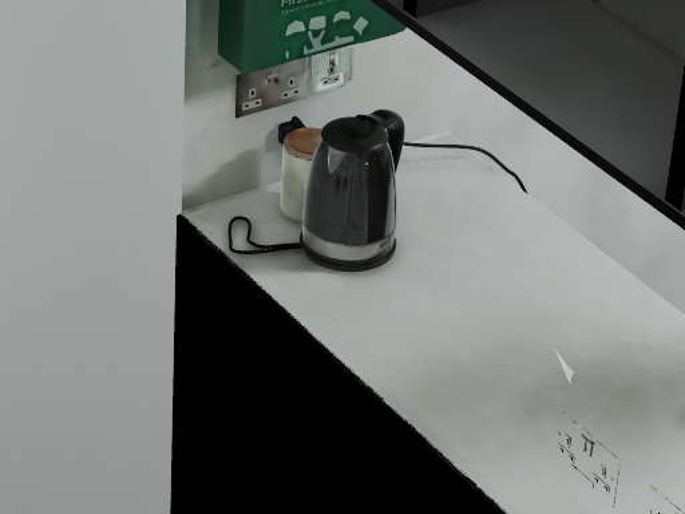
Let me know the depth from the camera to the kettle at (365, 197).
4.27 m
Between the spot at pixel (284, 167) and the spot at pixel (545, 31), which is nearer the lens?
The spot at pixel (545, 31)
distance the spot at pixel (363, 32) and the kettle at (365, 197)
0.31 m
